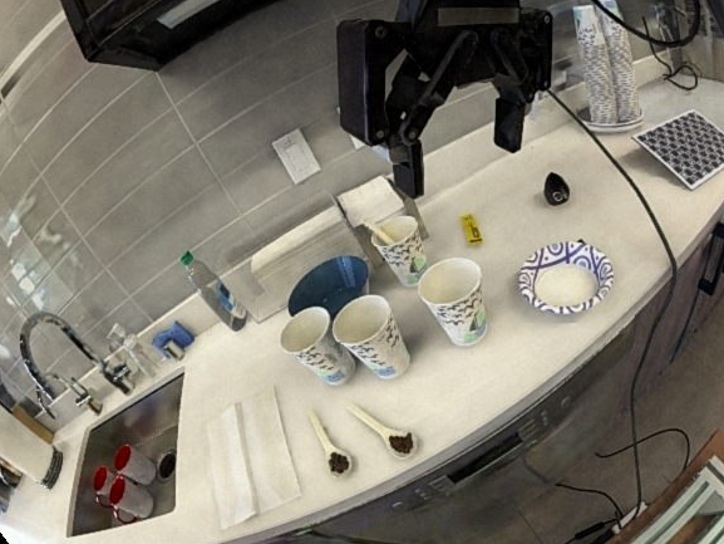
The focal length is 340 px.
**Question:** What distance is the white napkin at pixel (262, 473) from the camera at?
**Answer:** about 462 millimeters

**Question:** What distance is the dishwasher door at pixel (526, 449) from the camera at?
**Answer:** about 489 millimeters

**Question:** What distance is the spot at pixel (698, 382) from the camera at?
**Answer:** about 760 millimeters

**Question:** What distance is the paper cup at pixel (437, 285) from the camera at?
**Answer:** about 486 millimeters

**Question:** What distance is the spot at pixel (161, 202) from the camera at?
**Answer:** about 697 millimeters

**Question:** What distance is the patterned paper dish at pixel (576, 285) from the camera at?
**Answer:** about 452 millimeters

**Question:** Please compare the spot at pixel (244, 38) and the spot at pixel (437, 469) and say which is nearer to the camera.
**Answer:** the spot at pixel (437, 469)

**Question:** From where this photo was taken, how far away is the spot at pixel (434, 295)?
**Answer:** about 486 millimeters

